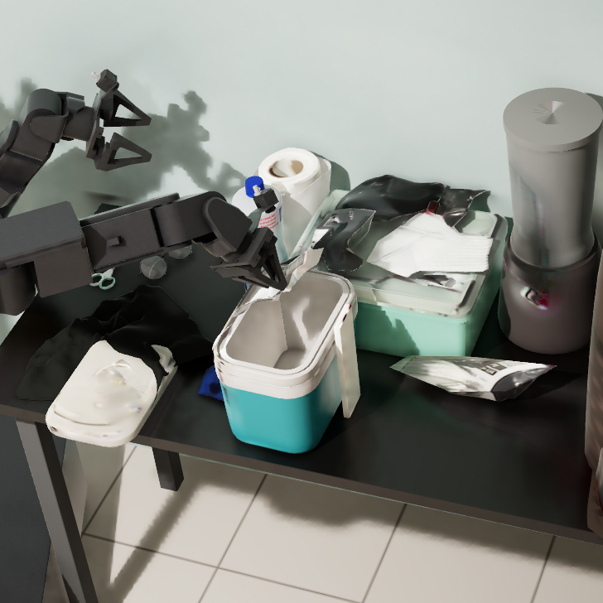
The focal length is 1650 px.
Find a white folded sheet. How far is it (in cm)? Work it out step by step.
Location: (461, 251)
Endpoints: (374, 247), (492, 238)
Size in pixels = √((492 - 374)² + (247 - 238)²) = 118 px
True size ≈ 19.4 cm
Distance = focal length × true size / size in pixels = 1650 × 19.4 / 118 = 271.3 cm
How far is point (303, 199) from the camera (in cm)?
280.8
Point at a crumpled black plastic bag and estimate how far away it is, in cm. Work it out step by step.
Location: (332, 233)
Endpoints: (310, 246), (446, 188)
Size in pixels = √((446 - 310)² + (246 - 188)²) = 148 px
True size ≈ 26.1 cm
Distance = focal length × true size / size in pixels = 1650 × 26.1 / 148 = 291.0 cm
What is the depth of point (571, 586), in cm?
320.6
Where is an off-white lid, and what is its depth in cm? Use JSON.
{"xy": [113, 420], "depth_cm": 263.6}
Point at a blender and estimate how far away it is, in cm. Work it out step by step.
Location: (537, 142)
Endpoints: (552, 87), (552, 268)
Size in pixels = 268 - 87 = 181 px
True size ≈ 28.4 cm
Distance = focal length × true size / size in pixels = 1650 × 28.4 / 181 = 258.9 cm
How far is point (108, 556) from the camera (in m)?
3.400
